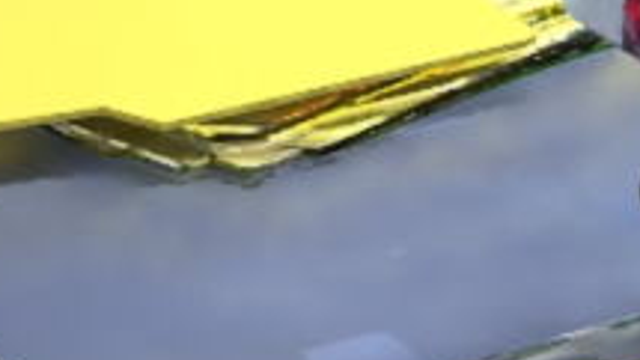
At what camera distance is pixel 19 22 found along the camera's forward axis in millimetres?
2474

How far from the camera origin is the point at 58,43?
2.452m

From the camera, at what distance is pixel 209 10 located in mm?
2490

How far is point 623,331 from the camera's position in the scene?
7.384 ft

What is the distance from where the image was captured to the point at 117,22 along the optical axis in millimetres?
2476

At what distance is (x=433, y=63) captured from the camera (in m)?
2.438

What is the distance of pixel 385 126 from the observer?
2.437m

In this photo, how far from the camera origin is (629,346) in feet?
7.341
